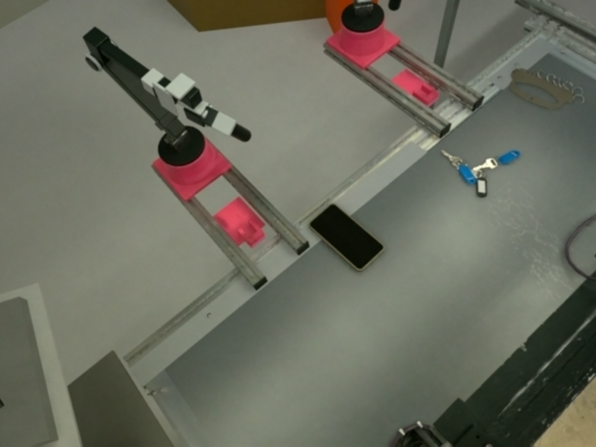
range to the key holder at pixel <556, 90> - 1033 millimeters
far object the point at <587, 395> vs the point at <563, 114> - The point at <563, 114>
the phone at pixel <327, 229> depth - 922 millimeters
the point at <315, 365>-to-point at <443, 113> depth gap - 226 millimeters
